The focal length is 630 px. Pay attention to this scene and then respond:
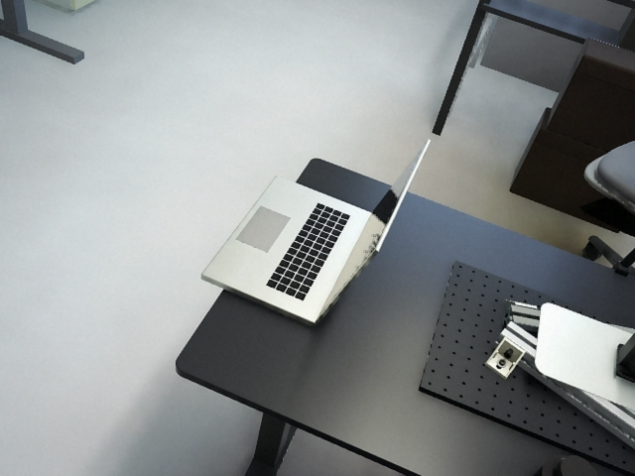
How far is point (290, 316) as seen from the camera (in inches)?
40.68

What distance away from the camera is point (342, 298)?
42.79 inches

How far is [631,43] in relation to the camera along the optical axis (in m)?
2.309

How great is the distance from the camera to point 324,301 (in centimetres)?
105.6

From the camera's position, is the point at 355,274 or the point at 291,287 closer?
the point at 355,274

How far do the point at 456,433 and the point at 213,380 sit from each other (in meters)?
0.369

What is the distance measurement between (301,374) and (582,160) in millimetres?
1868

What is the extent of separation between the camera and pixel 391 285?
1131 mm

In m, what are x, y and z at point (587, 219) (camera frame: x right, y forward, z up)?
(1.099, 2.572, 0.075)

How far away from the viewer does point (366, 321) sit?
3.479 feet

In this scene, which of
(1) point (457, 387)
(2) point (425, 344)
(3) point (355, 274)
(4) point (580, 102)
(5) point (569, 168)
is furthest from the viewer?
(5) point (569, 168)

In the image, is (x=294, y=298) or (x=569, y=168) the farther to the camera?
(x=569, y=168)

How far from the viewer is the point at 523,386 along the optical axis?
100.9 centimetres

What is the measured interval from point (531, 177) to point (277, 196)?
164.0 cm

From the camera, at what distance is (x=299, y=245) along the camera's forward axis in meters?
1.137

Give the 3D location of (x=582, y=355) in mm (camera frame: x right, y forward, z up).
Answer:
(427, 1019, -189)

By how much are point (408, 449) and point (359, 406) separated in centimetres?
9.3
